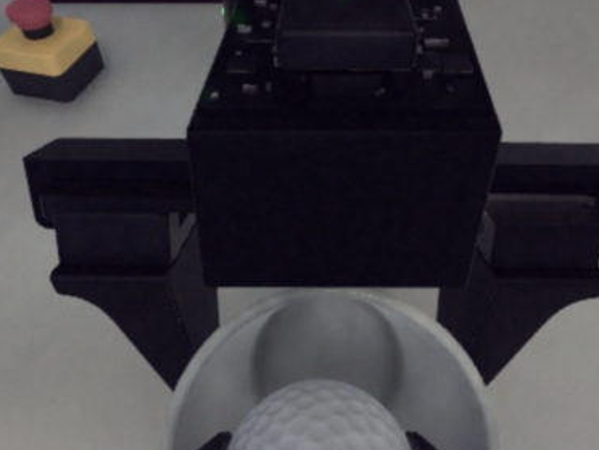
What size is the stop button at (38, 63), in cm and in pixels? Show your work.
True size ~ 9.0 cm
Edge pixels: (21, 94), (66, 17)
Size in the image = sqrt((66 - 21)**2 + (94 - 17)**2) = 89 px
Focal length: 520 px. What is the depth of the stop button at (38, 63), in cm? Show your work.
Depth = focal length * true size / size in the image = 520 * 9.0 / 89 = 52.6 cm
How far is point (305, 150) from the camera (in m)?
0.07
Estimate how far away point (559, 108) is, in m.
0.53
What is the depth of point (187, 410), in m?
0.13
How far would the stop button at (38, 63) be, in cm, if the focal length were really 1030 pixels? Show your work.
Depth = focal length * true size / size in the image = 1030 * 9.0 / 89 = 104.2 cm
